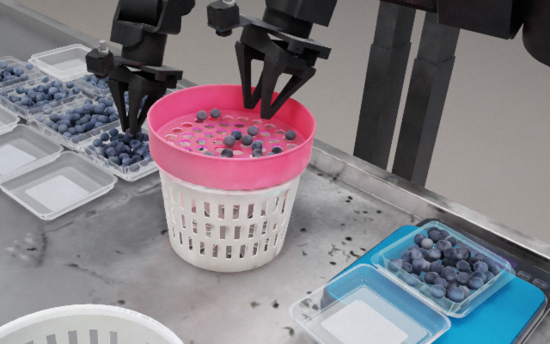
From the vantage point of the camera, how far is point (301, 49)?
0.661m

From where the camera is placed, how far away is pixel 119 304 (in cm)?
66.6

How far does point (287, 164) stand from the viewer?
0.654 meters

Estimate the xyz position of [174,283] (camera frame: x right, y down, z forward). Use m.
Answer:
(-0.113, 0.126, 0.702)

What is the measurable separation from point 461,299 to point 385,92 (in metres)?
0.649

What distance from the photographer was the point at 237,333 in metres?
0.646

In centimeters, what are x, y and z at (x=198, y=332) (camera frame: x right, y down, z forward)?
(-8.0, 16.6, 64.2)

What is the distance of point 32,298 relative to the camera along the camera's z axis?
2.173 ft

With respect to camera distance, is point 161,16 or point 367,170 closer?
point 161,16

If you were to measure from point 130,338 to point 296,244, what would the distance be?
32.5cm

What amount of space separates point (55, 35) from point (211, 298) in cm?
86.7

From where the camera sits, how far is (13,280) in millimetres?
684

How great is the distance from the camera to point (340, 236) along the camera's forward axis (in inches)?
31.64

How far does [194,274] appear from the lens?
0.717 metres

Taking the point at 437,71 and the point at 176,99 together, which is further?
the point at 437,71

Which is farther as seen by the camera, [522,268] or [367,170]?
[367,170]

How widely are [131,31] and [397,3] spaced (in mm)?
351
